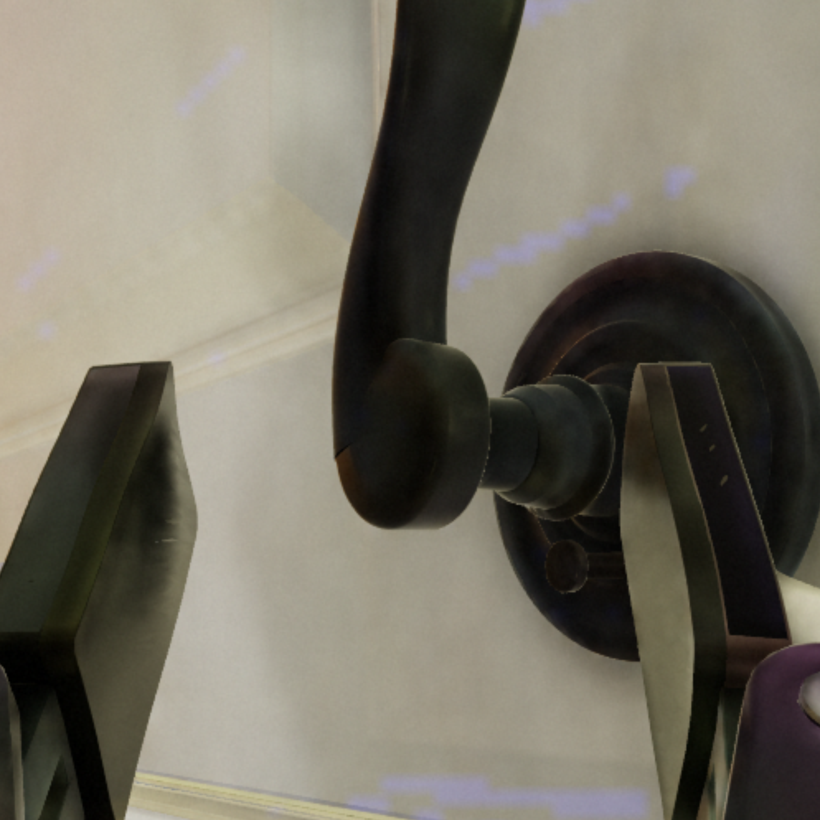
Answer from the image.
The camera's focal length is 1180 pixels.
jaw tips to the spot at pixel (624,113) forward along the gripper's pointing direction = 100 mm
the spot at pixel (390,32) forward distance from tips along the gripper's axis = 166 mm
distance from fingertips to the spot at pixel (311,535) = 153 mm
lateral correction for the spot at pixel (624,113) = Right
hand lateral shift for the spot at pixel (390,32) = 9 mm left
